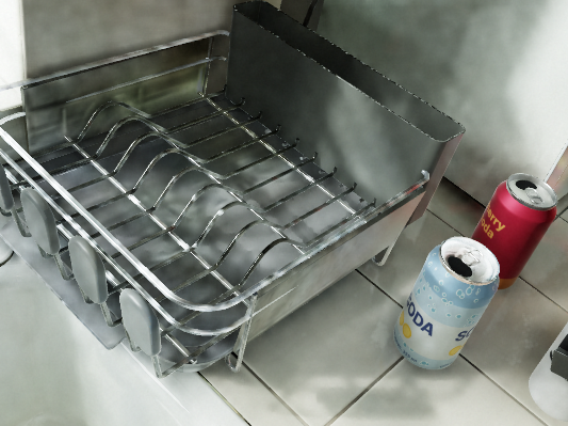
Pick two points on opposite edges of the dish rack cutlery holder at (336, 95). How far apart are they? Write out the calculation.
Physical size ≈ 12.4 cm
Opposite edges: (301, 153), (360, 59)
Size in the image = √((360 - 301)² + (153 - 59)²) = 111 px
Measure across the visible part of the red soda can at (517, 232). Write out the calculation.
Physical size ≈ 6.5 cm
Opposite edges: (484, 211), (537, 245)
Size in the image = √((537 - 484)² + (245 - 211)²) = 63 px
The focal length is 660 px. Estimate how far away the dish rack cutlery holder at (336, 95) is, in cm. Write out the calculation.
Depth = focal length × physical size / size in the image = 660 × 12.4 / 111 = 73.7 cm
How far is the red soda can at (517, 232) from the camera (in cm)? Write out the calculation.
Depth = focal length × physical size / size in the image = 660 × 6.5 / 63 = 68.1 cm
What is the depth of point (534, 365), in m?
0.661
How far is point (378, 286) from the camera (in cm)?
68.9
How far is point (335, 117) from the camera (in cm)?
69.7
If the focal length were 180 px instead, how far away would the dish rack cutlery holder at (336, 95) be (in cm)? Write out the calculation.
Depth = focal length × physical size / size in the image = 180 × 12.4 / 111 = 20.1 cm
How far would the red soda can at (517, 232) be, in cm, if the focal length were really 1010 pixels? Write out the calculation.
Depth = focal length × physical size / size in the image = 1010 × 6.5 / 63 = 104.2 cm
